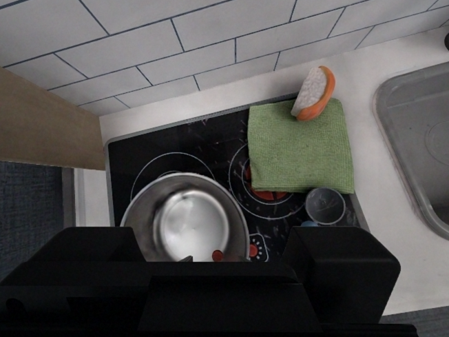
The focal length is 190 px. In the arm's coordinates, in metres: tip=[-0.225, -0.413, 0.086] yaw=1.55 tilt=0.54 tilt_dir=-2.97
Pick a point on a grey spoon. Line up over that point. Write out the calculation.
Grey spoon: pixel (329, 201)
Spot straight below the gripper: (221, 238)
Error right in the image ≈ 0.113 m
Error up in the image ≈ 0.040 m
Image right, in the arm's axes = (cos(yaw), sin(yaw)) = (cos(1.55), sin(1.55)) = (0.021, 1.000)
Image up, in the arm's axes = (-sin(yaw), cos(yaw)) = (-1.000, 0.021)
Move = error right × image right + error up × image up = 0.113 × (0.021, 1.000) + 0.040 × (-1.000, 0.021) = (-0.038, 0.114) m
Target = tip + move = (-0.225, -0.413) + (-0.038, 0.114) = (-0.263, -0.299) m
Length of the move = √((-0.038)² + 0.114²) = 0.120 m
Lined up before the move (within 0.02 m)? 0.120 ≥ 0.02, so no
